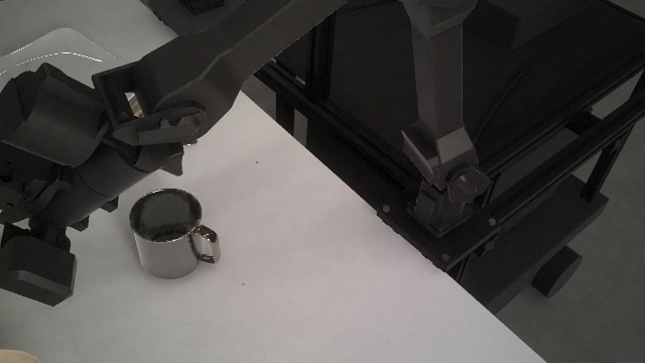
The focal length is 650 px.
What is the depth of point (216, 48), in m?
0.52
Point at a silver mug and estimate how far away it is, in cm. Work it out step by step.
Position in the image: (166, 248)
Edge pixels: (155, 190), (189, 274)
Apparent size = sqrt((189 - 155)^2 + (274 - 190)^2) = 91 px
Physical size ≈ 10.9 cm
Depth = focal length * physical size / apparent size = 650 * 10.9 / 91 = 77.9 cm
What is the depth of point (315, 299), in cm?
78.3
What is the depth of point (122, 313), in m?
0.76
